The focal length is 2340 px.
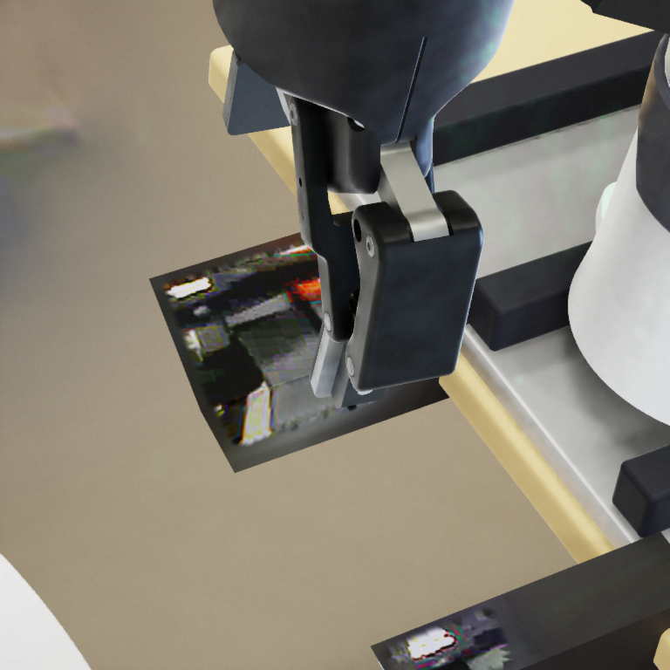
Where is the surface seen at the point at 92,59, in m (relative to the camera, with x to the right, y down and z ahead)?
(-0.265, -0.301, 2.562)

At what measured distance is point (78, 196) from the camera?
240.5 cm

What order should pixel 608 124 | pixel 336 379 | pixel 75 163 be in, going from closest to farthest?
pixel 336 379 → pixel 608 124 → pixel 75 163

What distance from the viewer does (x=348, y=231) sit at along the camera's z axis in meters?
0.61

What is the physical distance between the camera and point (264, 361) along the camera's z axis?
1.04 metres

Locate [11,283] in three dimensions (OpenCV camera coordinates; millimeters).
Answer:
(-319, -51, 2309)

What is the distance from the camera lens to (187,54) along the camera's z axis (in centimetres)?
258.4

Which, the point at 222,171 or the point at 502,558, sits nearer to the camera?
the point at 502,558

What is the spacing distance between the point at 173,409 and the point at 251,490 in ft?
0.40

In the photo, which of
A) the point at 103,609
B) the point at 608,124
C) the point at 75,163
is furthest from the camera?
the point at 75,163

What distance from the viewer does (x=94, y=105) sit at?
250.9cm

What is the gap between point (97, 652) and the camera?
2.00m

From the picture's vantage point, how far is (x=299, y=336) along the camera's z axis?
1050 millimetres

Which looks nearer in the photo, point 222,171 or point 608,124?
point 608,124

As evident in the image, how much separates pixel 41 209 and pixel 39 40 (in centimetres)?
27.5

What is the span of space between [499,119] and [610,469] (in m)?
0.21

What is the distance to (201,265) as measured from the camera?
1076 millimetres

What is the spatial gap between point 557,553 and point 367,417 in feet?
3.55

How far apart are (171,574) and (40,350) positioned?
298 millimetres

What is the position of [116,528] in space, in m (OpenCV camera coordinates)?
(-0.196, 0.174, 2.103)

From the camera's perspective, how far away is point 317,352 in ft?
2.12

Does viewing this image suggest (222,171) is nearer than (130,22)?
Yes

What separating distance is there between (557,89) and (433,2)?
62.6cm
